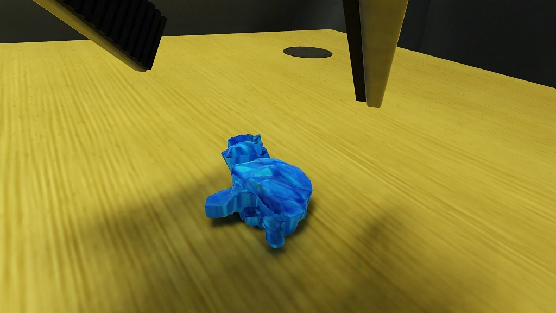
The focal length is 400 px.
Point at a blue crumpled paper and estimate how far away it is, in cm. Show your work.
Pixel: (258, 194)
Edges: (231, 174), (307, 209)
Size in pixels = sqrt((307 - 231)^2 + (209 - 174)^2) = 84 px
Actual size ≈ 3.5 cm
Distance = focal length * actual size / size in pixels = 400 * 3.5 / 84 = 16.7 cm
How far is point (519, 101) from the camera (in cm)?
34.2
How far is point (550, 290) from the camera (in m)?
0.140
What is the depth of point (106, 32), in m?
0.120
